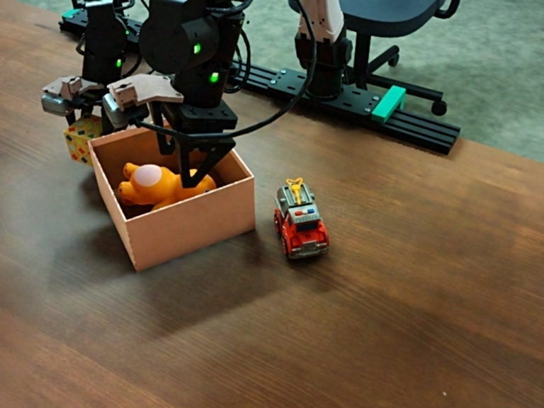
distance camera the spot at pixel (x=233, y=180)
Measure in cm.
Answer: 93.5 centimeters, roughly.
From the viewpoint of this shot, is the spot at pixel (x=368, y=164) under 200 centimeters away?
Answer: yes
Find the distance between the spot at pixel (x=233, y=180) and the spot at pixel (x=10, y=171). Measure in cm.
Answer: approx 37.8 centimeters
How much deeper does the spot at pixel (x=452, y=83) sit in the image than the spot at pixel (x=420, y=386) (cm)?
Answer: Around 177.1 centimeters deeper.
Is the spot at pixel (x=419, y=75) nearer the camera than the spot at pixel (x=10, y=171) is?
Answer: no
What depth would a depth sensor at the camera report for the spot at pixel (x=290, y=255) (cm)?
Answer: Roughly 85.5 centimeters.
